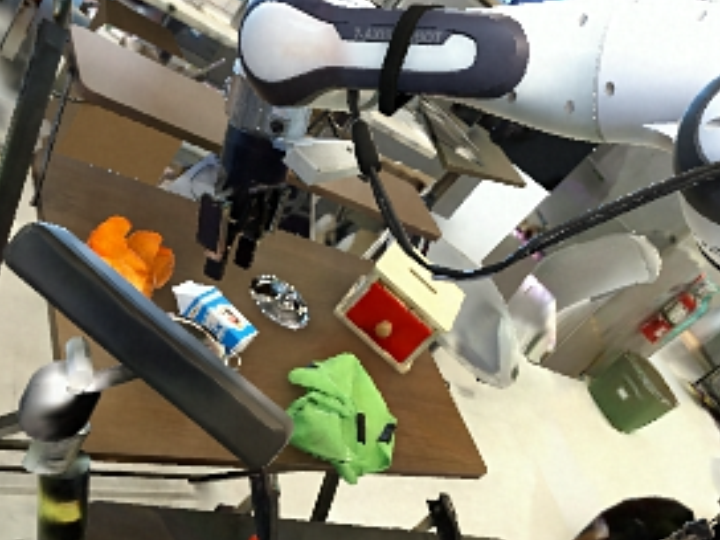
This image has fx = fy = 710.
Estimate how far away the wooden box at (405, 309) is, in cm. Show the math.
True size ~ 14.0 cm
Opposite edges: (367, 275), (436, 336)
Size in the image = sqrt((436 - 367)**2 + (336 - 275)**2) = 92 px
Distance = focal length * true size / size in the image = 710 * 14.0 / 92 = 108.0 cm
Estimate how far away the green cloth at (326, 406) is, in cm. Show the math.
True size ~ 15.9 cm
Opposite edges: (303, 368), (369, 473)
Size in the image = sqrt((369 - 303)**2 + (473 - 368)**2) = 124 px
Distance = focal length * true size / size in the image = 710 * 15.9 / 124 = 91.0 cm
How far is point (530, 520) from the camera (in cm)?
244.5
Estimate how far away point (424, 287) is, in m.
1.097
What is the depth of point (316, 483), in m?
1.868
